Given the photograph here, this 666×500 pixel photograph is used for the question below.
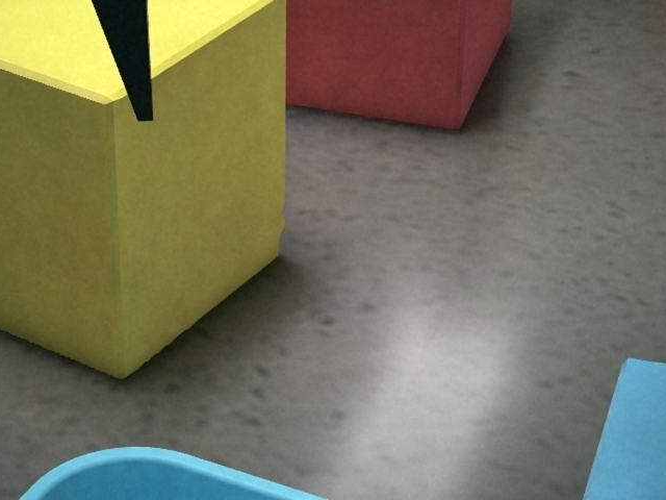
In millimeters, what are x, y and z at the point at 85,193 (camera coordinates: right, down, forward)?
(-44, -10, 382)

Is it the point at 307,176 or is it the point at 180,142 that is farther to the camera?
the point at 307,176

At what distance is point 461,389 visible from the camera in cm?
40.2

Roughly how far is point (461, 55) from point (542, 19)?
66 millimetres

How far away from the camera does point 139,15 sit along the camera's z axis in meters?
0.22

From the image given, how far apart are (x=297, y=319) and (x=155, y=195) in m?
0.04

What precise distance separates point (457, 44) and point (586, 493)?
0.20 m

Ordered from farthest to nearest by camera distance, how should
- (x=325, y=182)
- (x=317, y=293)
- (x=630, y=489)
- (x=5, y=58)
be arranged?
1. (x=325, y=182)
2. (x=317, y=293)
3. (x=5, y=58)
4. (x=630, y=489)

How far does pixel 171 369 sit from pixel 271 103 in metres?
0.06

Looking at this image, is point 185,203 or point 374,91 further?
point 374,91

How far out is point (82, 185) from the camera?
38.2cm

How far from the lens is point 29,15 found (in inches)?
15.56

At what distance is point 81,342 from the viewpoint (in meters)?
0.40

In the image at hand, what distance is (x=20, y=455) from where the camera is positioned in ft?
1.26

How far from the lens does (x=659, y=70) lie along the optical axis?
0.51m

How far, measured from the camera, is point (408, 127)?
1.591ft

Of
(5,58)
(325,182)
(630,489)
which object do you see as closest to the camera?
(630,489)

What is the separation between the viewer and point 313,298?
0.43 metres

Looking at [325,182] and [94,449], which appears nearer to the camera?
[94,449]

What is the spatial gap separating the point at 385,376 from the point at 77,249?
0.06 meters

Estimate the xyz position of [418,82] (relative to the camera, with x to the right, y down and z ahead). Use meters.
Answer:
(0.019, -0.037, 0.478)

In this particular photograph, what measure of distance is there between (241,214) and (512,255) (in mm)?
59

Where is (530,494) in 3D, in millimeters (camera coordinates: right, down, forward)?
(34, 42, 376)
